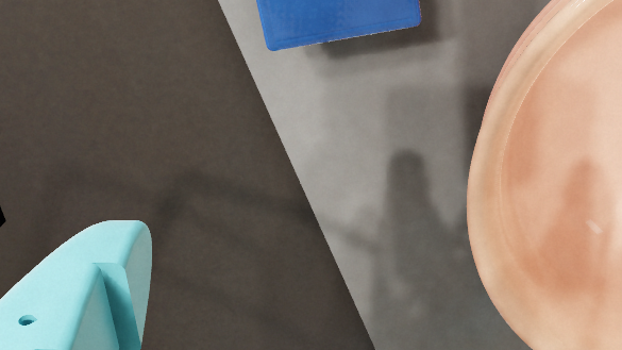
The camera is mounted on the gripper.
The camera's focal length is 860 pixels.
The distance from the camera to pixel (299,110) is 8.0 in.
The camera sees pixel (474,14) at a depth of 7.5 in.
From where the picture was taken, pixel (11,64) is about 7.9 in away.
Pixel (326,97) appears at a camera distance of 7.9 in.
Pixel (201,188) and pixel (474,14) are 3.1 in apart.
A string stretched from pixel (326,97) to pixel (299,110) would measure 0.3 in.
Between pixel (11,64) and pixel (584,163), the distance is 5.3 in.
